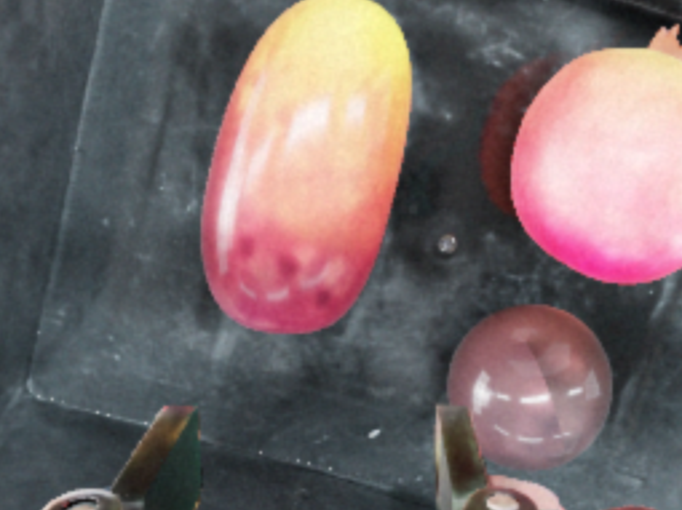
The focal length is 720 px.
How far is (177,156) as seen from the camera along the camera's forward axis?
0.949 feet

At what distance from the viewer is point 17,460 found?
27.8cm

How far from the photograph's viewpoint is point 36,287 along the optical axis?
11.56 inches

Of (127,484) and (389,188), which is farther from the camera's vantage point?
(389,188)

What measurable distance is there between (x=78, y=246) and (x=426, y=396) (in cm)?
15.6

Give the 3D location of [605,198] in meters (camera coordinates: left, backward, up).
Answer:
(-0.082, -0.218, 0.017)

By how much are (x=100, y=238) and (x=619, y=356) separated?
222 mm

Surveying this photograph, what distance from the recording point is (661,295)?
29.6 centimetres

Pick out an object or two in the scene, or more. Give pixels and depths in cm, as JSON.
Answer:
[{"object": "mangosteen", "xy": [541, 388], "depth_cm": 24.6}]

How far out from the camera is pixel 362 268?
25.4 cm

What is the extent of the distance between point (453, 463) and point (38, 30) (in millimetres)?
191

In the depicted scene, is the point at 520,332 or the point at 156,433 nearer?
the point at 156,433

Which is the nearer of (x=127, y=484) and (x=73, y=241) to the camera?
(x=127, y=484)

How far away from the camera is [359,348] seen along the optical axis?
306 millimetres

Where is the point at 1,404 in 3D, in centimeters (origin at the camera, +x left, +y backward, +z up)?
(13.2, -29.5, -5.9)

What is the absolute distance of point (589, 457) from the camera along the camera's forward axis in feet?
1.03

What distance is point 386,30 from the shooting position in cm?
23.8

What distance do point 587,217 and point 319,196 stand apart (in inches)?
3.36
